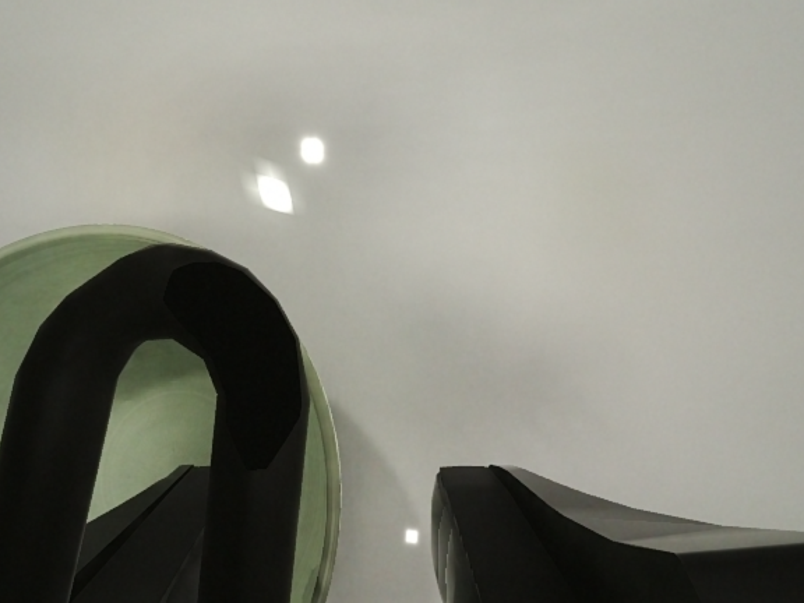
Shift the hand to face pixel (25, 325): how much over and up or down?
10.2 cm to the left, then 3.2 cm up
Before approaching pixel (50, 232), how far must I move horizontally and vertically to be lined up?
7.8 cm to the left, then 5.8 cm up
Tell the distance of the fingers tips to pixel (166, 353).
~10.1 cm
Forward gap along the gripper's pointing direction between gripper tips and pixel (50, 232)?
~3.4 cm
Is pixel (25, 325) still farther away than 10 cm along the line the tool tip is pointing?
No
